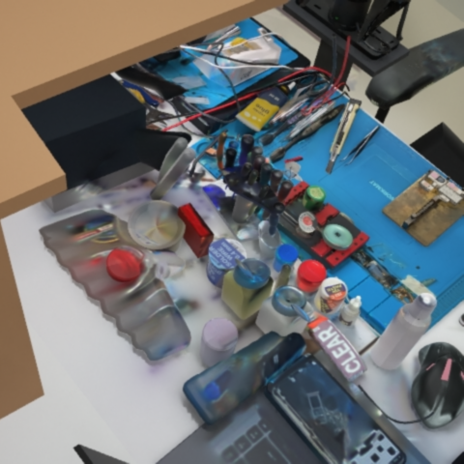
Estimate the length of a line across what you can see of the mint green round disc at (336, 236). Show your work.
True span ≈ 4.4 cm
Edge pixels: (323, 230), (351, 244)
Span in pixels = sqrt((351 - 323)^2 + (244 - 230)^2) = 31 px
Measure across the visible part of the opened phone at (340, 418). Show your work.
True span ≈ 8.4 cm
Edge pixels: (309, 448), (357, 403)
Span in pixels = sqrt((357 - 309)^2 + (448 - 403)^2) = 66 px
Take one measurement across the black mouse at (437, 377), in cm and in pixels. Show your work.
True span ≈ 11.0 cm
Edge pixels: (437, 342), (437, 429)
Span in pixels = 429 - 342 = 87 px
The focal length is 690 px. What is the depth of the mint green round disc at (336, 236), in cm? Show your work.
Depth = focal length * true span / span in pixels = 690 * 4.4 / 31 = 97.9 cm
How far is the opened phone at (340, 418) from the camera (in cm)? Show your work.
Depth = focal length * true span / span in pixels = 690 * 8.4 / 66 = 87.8 cm
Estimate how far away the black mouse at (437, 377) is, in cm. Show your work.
Depth = focal length * true span / span in pixels = 690 * 11.0 / 87 = 87.2 cm
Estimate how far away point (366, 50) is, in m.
1.201
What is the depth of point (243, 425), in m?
0.844
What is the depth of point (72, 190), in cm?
100.1
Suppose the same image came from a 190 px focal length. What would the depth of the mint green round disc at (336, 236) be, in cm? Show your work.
Depth = focal length * true span / span in pixels = 190 * 4.4 / 31 = 27.0 cm
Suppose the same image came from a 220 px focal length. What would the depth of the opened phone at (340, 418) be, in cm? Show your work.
Depth = focal length * true span / span in pixels = 220 * 8.4 / 66 = 28.0 cm
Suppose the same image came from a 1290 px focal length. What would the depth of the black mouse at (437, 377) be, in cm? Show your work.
Depth = focal length * true span / span in pixels = 1290 * 11.0 / 87 = 163.1 cm
